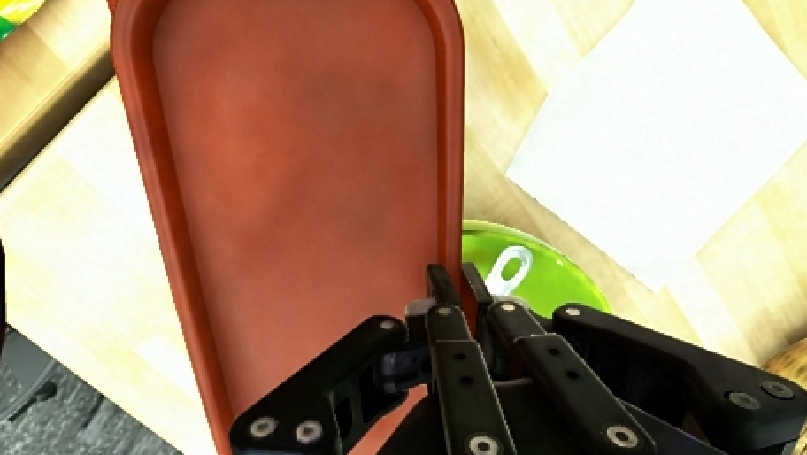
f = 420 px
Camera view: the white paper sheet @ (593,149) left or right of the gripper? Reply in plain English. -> Looks like right.
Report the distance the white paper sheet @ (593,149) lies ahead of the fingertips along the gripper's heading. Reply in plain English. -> Roughly 115 mm ahead of the tips.
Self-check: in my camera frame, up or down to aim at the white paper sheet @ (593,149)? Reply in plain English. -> Up, as the camera sees it.
